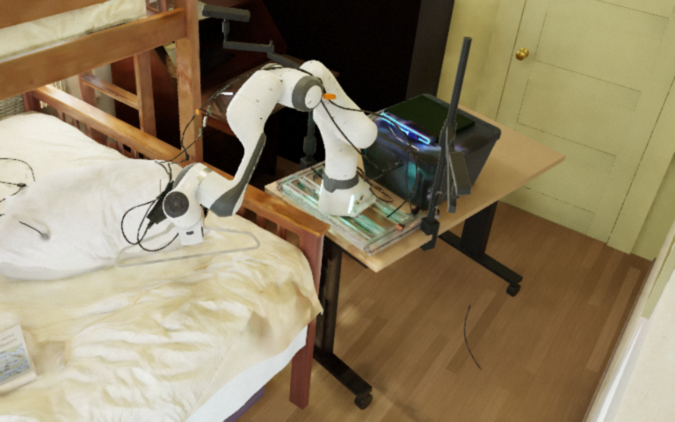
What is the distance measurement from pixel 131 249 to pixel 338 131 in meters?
0.768

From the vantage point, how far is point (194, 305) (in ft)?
6.445

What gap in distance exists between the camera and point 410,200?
2.538m

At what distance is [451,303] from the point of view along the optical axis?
3.308m

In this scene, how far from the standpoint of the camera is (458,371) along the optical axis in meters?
2.955

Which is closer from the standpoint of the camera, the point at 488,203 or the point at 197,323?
the point at 197,323

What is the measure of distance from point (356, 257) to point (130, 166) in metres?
0.823

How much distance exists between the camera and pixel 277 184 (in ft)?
8.360

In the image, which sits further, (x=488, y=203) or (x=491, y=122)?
(x=491, y=122)

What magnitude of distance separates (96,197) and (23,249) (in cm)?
26.1

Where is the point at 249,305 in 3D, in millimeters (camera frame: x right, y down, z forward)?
(-269, 288, 2056)

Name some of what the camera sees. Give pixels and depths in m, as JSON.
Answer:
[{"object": "grey coat hanger", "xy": [243, 249], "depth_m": 2.091}]

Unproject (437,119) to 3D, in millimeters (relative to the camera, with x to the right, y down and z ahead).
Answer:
(381, -350, 2572)

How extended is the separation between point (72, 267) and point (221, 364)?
560mm

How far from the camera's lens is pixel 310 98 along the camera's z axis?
1.916m

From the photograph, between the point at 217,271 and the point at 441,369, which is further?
the point at 441,369

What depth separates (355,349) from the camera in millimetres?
3006

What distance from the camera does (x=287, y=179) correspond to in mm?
2565
